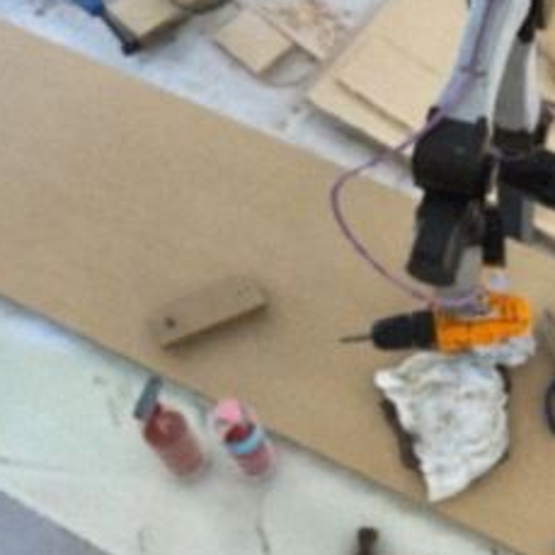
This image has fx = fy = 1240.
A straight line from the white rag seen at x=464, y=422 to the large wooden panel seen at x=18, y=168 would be 77 cm long.
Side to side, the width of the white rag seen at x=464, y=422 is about 14 cm.
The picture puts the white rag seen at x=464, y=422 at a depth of 159 cm.
